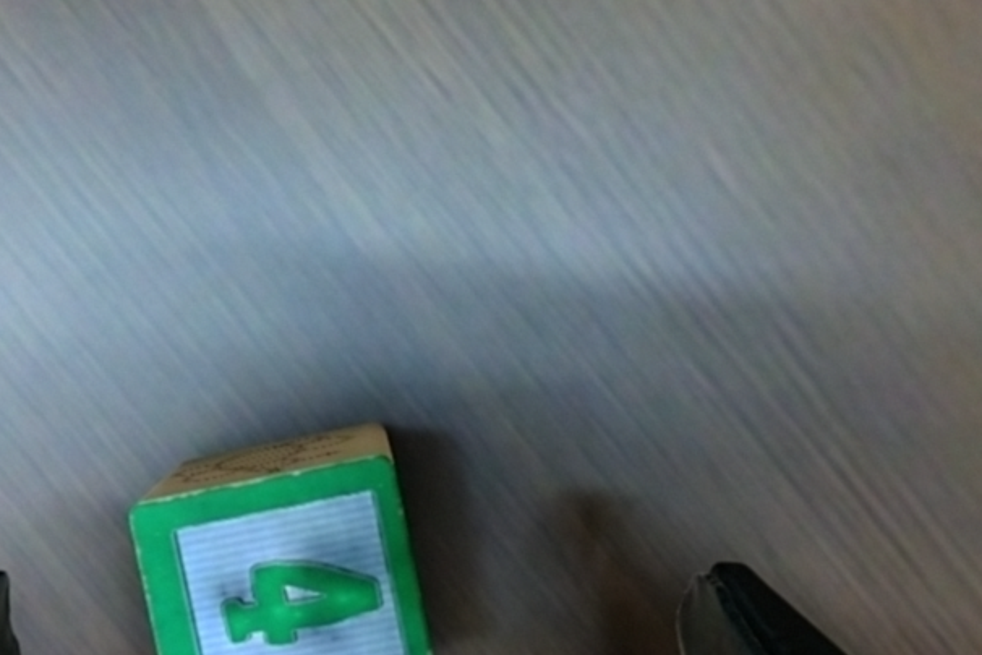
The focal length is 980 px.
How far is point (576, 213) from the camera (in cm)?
13.5
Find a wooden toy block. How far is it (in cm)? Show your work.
Position in the image: (292, 620)
Edges: (150, 617), (414, 564)
Apparent size = √((414 - 150)² + (617 - 564)²) = 269 px
Physical size ≈ 2.9 cm
Distance from the camera = focal length × physical size / apparent size = 980 × 2.9 / 269 = 10.6 cm
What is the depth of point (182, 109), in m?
0.135
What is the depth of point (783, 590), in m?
0.138
